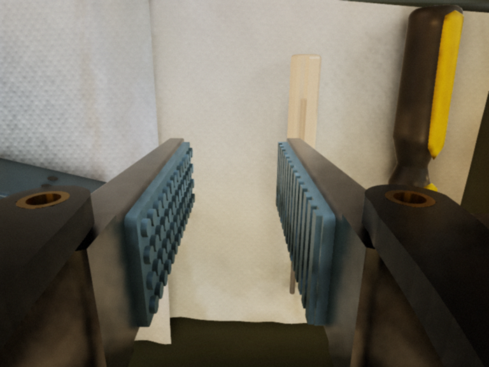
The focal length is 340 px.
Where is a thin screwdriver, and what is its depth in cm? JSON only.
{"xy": [302, 118], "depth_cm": 17.6}
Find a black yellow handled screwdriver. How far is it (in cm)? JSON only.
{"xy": [428, 110], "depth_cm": 16.8}
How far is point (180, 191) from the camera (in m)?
0.087
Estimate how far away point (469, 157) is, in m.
0.199
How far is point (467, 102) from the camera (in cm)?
18.9
